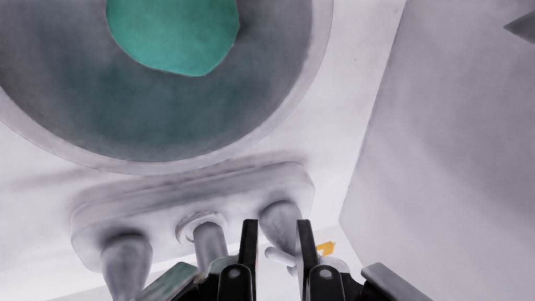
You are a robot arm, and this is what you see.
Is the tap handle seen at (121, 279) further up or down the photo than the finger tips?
down
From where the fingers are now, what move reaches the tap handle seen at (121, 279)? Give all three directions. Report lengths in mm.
left: 85mm / down: 33mm / forward: 6mm
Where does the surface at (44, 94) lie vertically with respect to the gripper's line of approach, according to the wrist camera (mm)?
up: 66mm
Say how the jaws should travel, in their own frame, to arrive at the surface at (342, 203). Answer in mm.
right: 60mm / down: 46mm / forward: 115mm
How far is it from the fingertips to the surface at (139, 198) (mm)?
90mm
